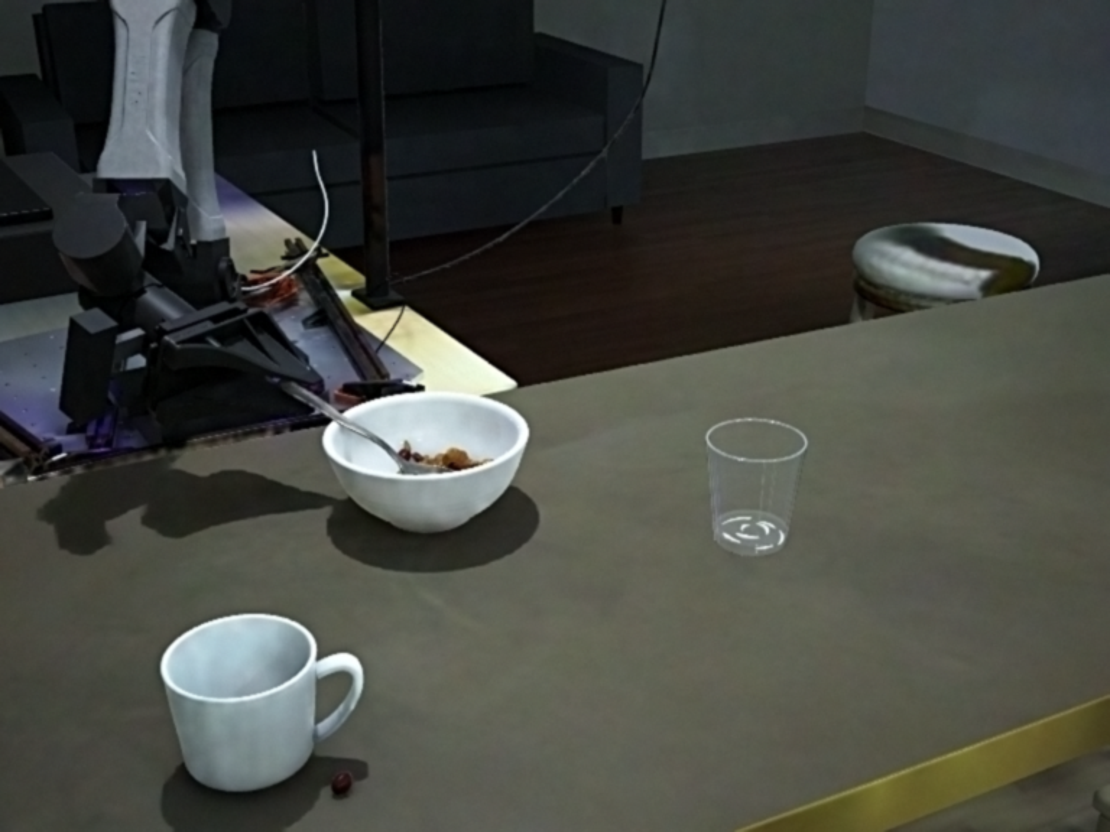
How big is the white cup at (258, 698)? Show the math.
True span: about 11.1 cm
Endpoints: (173, 721), (362, 671)
Apparent span = sqrt((362 - 173)^2 + (721 - 671)^2) = 196 px
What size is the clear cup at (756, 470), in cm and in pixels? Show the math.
True span: about 10.9 cm
Endpoints: (756, 418), (756, 556)
Apparent span = 556 - 418 = 138 px
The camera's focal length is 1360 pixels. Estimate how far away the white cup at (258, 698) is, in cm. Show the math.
Distance from the camera = focal length * true span / apparent span = 1360 * 11.1 / 196 = 77.0 cm
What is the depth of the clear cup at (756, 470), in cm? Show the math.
Distance from the camera = focal length * true span / apparent span = 1360 * 10.9 / 138 = 107.4 cm
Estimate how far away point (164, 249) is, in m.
1.145
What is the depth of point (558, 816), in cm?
78.2
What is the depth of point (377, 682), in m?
0.903
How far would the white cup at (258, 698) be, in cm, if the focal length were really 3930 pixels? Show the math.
Distance from the camera = focal length * true span / apparent span = 3930 * 11.1 / 196 = 222.6 cm
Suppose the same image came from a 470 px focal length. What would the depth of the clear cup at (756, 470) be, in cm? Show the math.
Distance from the camera = focal length * true span / apparent span = 470 * 10.9 / 138 = 37.1 cm
